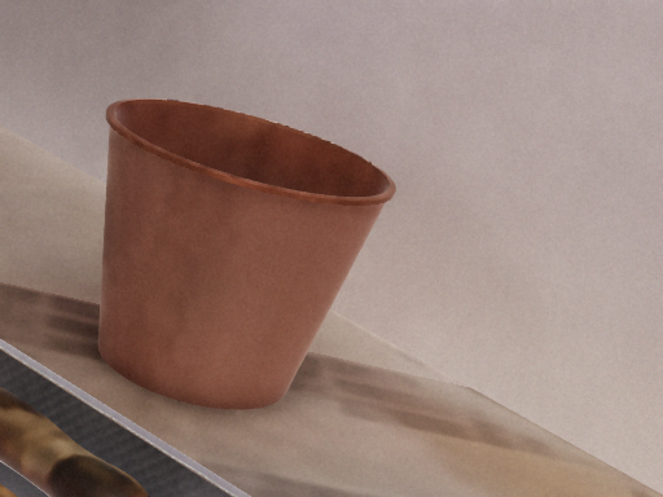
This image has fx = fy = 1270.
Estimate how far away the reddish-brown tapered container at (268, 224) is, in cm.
52.0
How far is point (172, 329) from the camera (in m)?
0.510
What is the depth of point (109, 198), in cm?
52.2
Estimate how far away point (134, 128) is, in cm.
55.7
